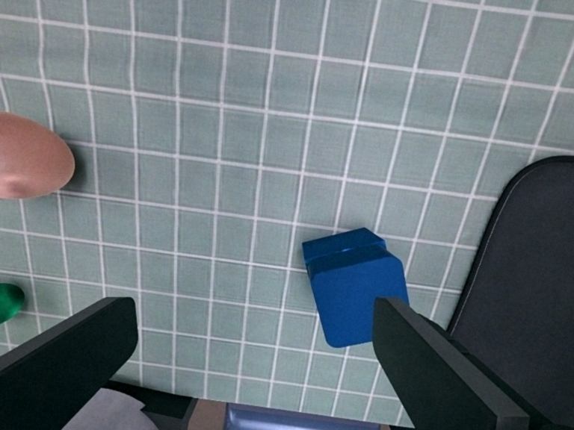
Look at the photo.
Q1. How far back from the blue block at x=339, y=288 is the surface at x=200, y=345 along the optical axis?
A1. Approximately 8.6 cm

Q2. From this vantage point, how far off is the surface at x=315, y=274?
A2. Approximately 12.3 cm

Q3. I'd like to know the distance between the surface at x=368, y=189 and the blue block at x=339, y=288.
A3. Approximately 9.5 cm

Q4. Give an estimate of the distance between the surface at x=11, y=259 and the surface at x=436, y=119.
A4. Approximately 43.5 cm

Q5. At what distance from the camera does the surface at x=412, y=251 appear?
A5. Approximately 18.1 cm

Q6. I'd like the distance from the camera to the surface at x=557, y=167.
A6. Approximately 15.7 cm

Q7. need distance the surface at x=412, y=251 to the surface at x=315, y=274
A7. Approximately 11.8 cm

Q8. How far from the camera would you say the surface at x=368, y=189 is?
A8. Approximately 17.1 cm

